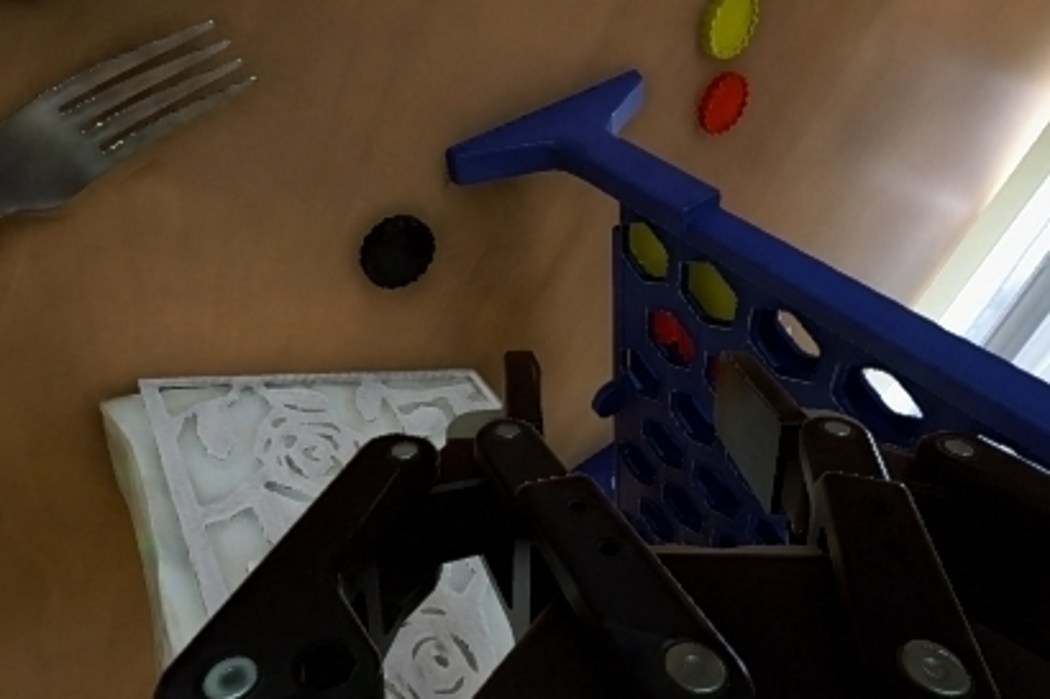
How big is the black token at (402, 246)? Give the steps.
Actual span ≈ 3.2 cm
Edge pixels: (368, 280), (425, 224)
Span in the image = sqrt((425 - 368)^2 + (280 - 224)^2) = 80 px
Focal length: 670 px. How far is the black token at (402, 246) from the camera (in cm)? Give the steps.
Distance from the camera = focal length * actual span / span in the image = 670 * 3.2 / 80 = 26.8 cm
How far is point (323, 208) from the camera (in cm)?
24.6
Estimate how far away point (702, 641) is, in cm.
7.1
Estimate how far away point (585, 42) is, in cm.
27.6
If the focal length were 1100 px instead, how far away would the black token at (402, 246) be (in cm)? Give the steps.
Distance from the camera = focal length * actual span / span in the image = 1100 * 3.2 / 80 = 44.0 cm
